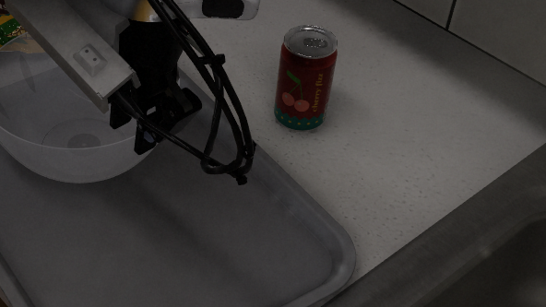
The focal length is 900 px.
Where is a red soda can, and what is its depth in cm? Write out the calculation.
Location: (294, 88)
Endpoints: (295, 131), (313, 25)
Apparent size = sqrt((313 - 295)**2 + (131 - 25)**2) = 108 px
Actual size ~ 11.3 cm
Depth = focal length * actual size / apparent size = 900 * 11.3 / 108 = 94.2 cm
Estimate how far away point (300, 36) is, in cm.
92.3
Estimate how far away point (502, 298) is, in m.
0.94
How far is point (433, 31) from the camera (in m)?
1.10
